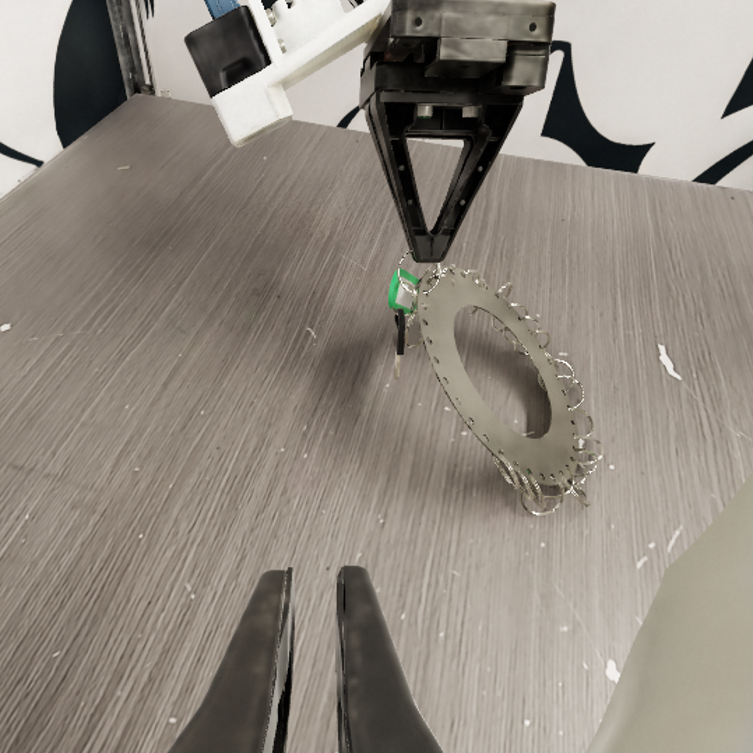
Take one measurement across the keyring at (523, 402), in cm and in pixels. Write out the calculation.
True size ~ 14.8 cm
Opposite edges: (427, 268), (581, 483)
Size in the image = sqrt((581 - 427)**2 + (483 - 268)**2) = 264 px
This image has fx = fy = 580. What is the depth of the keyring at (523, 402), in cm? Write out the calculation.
Depth = focal length * true size / size in the image = 580 * 14.8 / 264 = 32.5 cm
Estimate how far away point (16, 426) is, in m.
0.347
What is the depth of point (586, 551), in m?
0.308
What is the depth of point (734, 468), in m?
0.347
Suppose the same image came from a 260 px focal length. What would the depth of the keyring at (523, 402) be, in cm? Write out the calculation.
Depth = focal length * true size / size in the image = 260 * 14.8 / 264 = 14.6 cm
